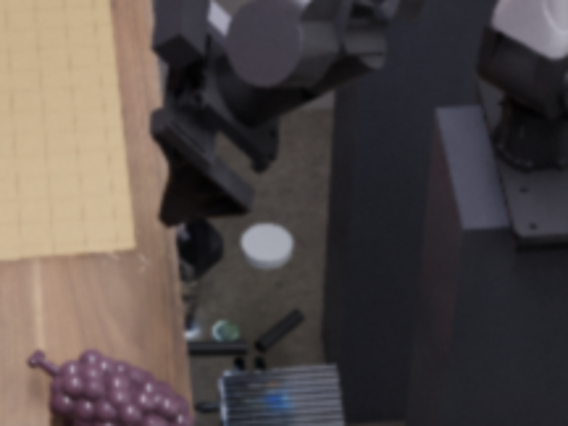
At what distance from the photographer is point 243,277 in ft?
10.428

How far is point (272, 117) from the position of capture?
5.697 ft

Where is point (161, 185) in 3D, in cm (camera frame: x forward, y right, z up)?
(207.4, -9.9, 2.2)

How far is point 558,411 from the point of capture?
2.235 meters

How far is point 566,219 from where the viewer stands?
203.5 cm

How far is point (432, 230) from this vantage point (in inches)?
86.84

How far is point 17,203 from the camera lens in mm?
2052

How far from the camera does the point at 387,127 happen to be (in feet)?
8.755

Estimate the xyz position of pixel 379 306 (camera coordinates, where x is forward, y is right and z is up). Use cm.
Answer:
(287.2, 10.7, -10.5)

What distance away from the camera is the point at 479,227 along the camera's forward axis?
6.737 feet

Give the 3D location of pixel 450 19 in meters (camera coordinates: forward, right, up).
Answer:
(2.569, 0.166, 0.193)

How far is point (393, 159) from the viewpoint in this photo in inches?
106.44
